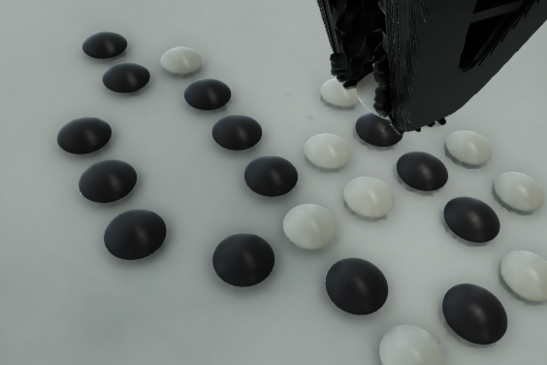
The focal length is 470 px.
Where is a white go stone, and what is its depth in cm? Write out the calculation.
Pixel: (171, 61)
Edges: (160, 60), (202, 60)
Span in the image = 202 − 160 = 42 px
True span ≈ 1.7 cm
Depth = focal length × true span ÷ span in the image = 470 × 1.7 ÷ 42 = 19.0 cm
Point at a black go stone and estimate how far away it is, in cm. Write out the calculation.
Pixel: (264, 168)
Edges: (244, 176), (297, 176)
Span in the image = 297 − 244 = 53 px
True span ≈ 1.8 cm
Depth = focal length × true span ÷ span in the image = 470 × 1.8 ÷ 53 = 16.0 cm
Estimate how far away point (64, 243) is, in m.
0.14
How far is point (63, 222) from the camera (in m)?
0.15
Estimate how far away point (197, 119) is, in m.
0.18
